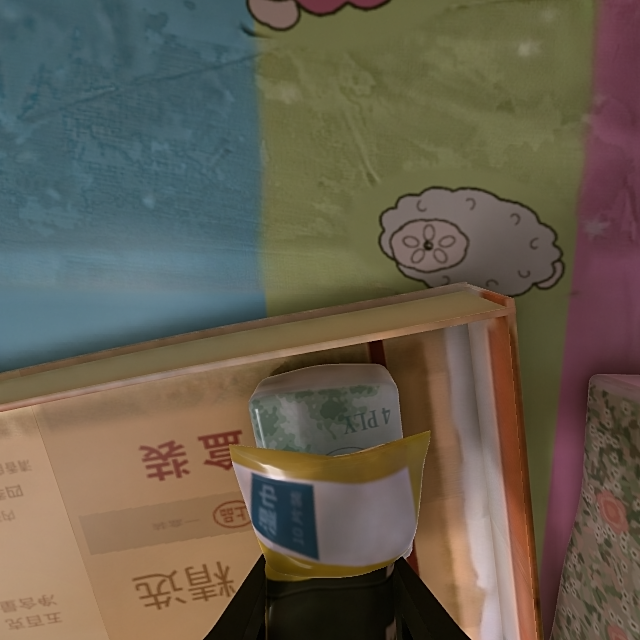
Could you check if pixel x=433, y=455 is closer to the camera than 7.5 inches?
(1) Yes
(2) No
1

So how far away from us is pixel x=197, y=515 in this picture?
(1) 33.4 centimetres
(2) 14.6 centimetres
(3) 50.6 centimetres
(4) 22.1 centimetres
2

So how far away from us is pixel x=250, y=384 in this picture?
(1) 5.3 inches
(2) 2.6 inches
1

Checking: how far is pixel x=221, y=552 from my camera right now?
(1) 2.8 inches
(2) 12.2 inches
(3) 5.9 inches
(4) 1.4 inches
3

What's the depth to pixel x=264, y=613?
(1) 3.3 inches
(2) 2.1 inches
1

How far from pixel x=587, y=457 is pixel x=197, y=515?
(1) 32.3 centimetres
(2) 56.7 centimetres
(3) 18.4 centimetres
3

